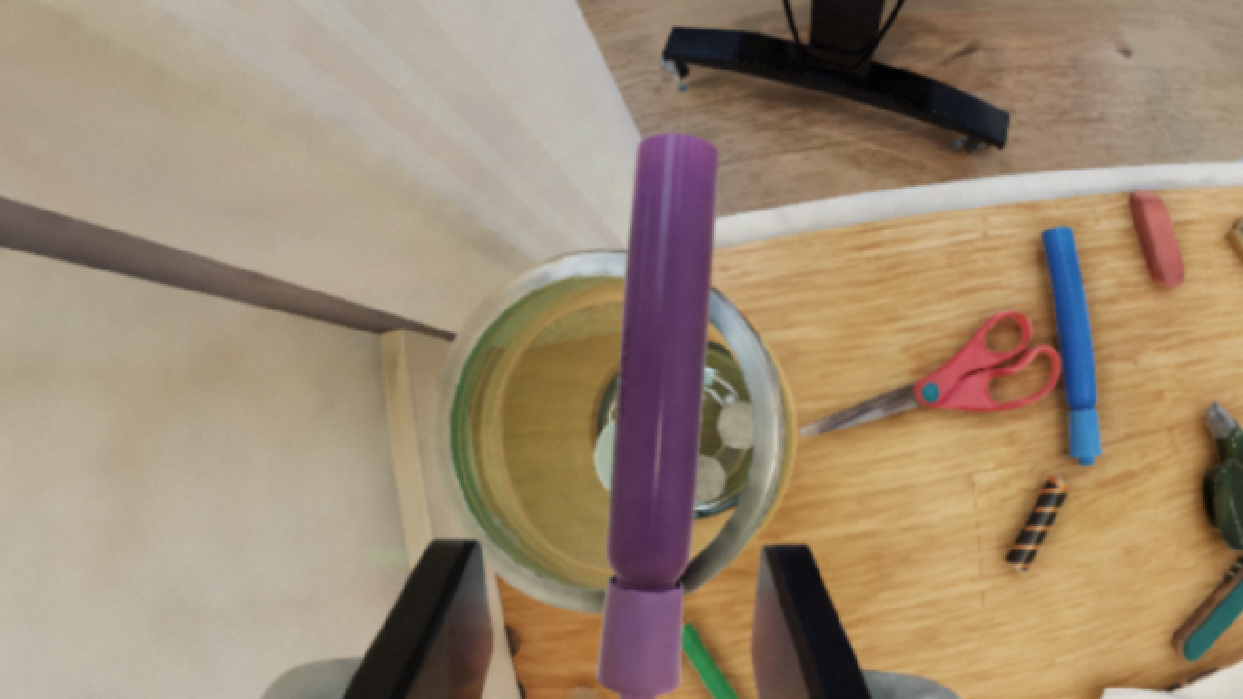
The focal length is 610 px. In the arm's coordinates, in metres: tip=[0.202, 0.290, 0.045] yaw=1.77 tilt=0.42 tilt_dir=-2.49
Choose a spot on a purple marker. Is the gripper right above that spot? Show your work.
Purple marker: at (651, 519)
Going straight down, the gripper lands at: (652, 554)
Gap right in the picture ≈ -0.001 m
Gap up in the picture ≈ 0.007 m
Picture right, in the arm's axes = (cos(yaw), sin(yaw)) = (cos(1.77), sin(1.77)) = (-0.198, 0.980)
Picture up, in the arm's axes = (-sin(yaw), cos(yaw)) = (-0.980, -0.198)
Move = gap right * picture right + gap up * picture up = -0.001 * (-0.198, 0.980) + 0.007 * (-0.980, -0.198) = (-0.007, -0.002) m
Goal = tip + move = (0.202, 0.290) + (-0.007, -0.002) = (0.195, 0.288) m
Distance to move = sqrt((-0.007)^2 + (-0.002)^2) = 0.007 m
Lined up (within 0.02 m)? 0.007 < 0.02, so yes
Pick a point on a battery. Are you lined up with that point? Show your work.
Battery: at (1025, 555)
Going straight down, the gripper lands at: (652, 554)
Gap right in the picture ≈ 0.153 m
Gap up in the picture ≈ -0.039 m
Picture right, in the arm's axes = (cos(yaw), sin(yaw)) = (cos(1.77), sin(1.77)) = (-0.198, 0.980)
Picture up, in the arm's axes = (-sin(yaw), cos(yaw)) = (-0.980, -0.198)
Move = gap right * picture right + gap up * picture up = 0.153 * (-0.198, 0.980) + (-0.039) * (-0.980, -0.198) = (0.008, 0.158) m
Goal = tip + move = (0.202, 0.290) + (0.008, 0.158) = (0.210, 0.448) m
Distance to move = sqrt(0.008^2 + 0.158^2) = 0.158 m
Lined up (within 0.02 m)? 0.158 >= 0.02, so no
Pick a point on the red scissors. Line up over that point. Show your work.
Red scissors: at (971, 391)
Going straight down, the gripper lands at: (652, 554)
Gap right in the picture ≈ 0.124 m
Gap up in the picture ≈ 0.041 m
Picture right, in the arm's axes = (cos(yaw), sin(yaw)) = (cos(1.77), sin(1.77)) = (-0.198, 0.980)
Picture up, in the arm's axes = (-sin(yaw), cos(yaw)) = (-0.980, -0.198)
Move = gap right * picture right + gap up * picture up = 0.124 * (-0.198, 0.980) + 0.041 * (-0.980, -0.198) = (-0.065, 0.113) m
Goal = tip + move = (0.202, 0.290) + (-0.065, 0.113) = (0.137, 0.403) m
Distance to move = sqrt((-0.065)^2 + 0.113^2) = 0.130 m
Lined up before the move (within 0.02 m)? 0.130 >= 0.02, so no
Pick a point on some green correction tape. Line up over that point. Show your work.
Green correction tape: at (1234, 517)
Going straight down, the gripper lands at: (652, 554)
Gap right in the picture ≈ 0.293 m
Gap up in the picture ≈ -0.029 m, ignoring height (the point only appears above the landing spot because of the viewpoint)
Picture right, in the arm's axes = (cos(yaw), sin(yaw)) = (cos(1.77), sin(1.77)) = (-0.198, 0.980)
Picture up, in the arm's axes = (-sin(yaw), cos(yaw)) = (-0.980, -0.198)
Move = gap right * picture right + gap up * picture up = 0.293 * (-0.198, 0.980) + (-0.029) * (-0.980, -0.198) = (-0.030, 0.293) m
Goal = tip + move = (0.202, 0.290) + (-0.030, 0.293) = (0.172, 0.583) m
Distance to move = sqrt((-0.030)^2 + 0.293^2) = 0.295 m
Lined up before the move (within 0.02 m)? 0.295 >= 0.02, so no
